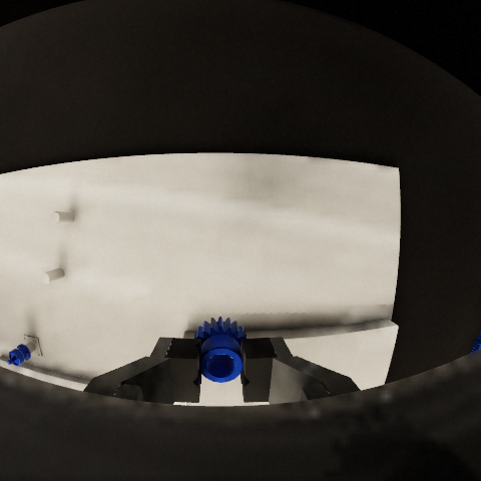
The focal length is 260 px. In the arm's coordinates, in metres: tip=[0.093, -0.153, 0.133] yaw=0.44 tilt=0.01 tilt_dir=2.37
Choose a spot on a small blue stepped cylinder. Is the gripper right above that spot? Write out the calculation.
Small blue stepped cylinder: pixel (17, 358)
Spot straight below the gripper: (220, 301)
Offset right in the image ~ -0.148 m
Offset up in the image ~ -0.047 m
Image right, in the arm's axes = (cos(yaw), sin(yaw)) = (cos(0.44), sin(0.44)) = (0.905, 0.426)
Image up, in the arm's axes = (-sin(yaw), cos(yaw)) = (-0.426, 0.905)
Move = offset right * image right + offset up * image up = -0.148 * (0.905, 0.426) + (-0.047) * (-0.426, 0.905) = (-0.114, -0.106) m
Target = tip + move = (0.093, -0.153) + (-0.114, -0.106) = (-0.021, -0.259) m
Distance to move = sqrt((-0.114)**2 + (-0.106)**2) = 0.156 m
Lined up (within 0.02 m)? 0.156 >= 0.02, so no
